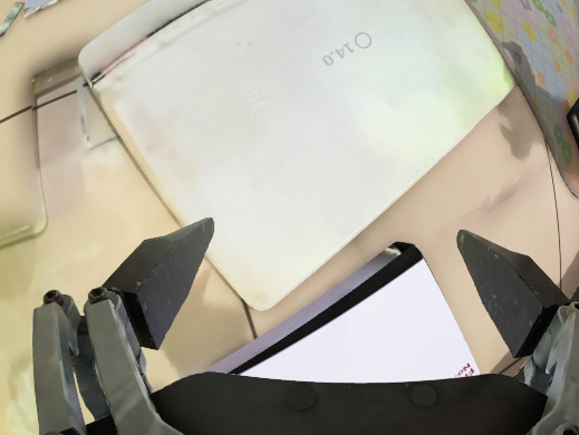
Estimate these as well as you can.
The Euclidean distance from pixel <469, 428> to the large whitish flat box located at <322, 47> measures twenty-five centimetres.
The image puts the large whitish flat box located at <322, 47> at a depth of twenty-two centimetres.
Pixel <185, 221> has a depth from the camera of twenty centimetres.
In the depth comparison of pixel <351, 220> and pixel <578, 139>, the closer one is pixel <351, 220>.
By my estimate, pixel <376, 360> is twenty-three centimetres from the camera.
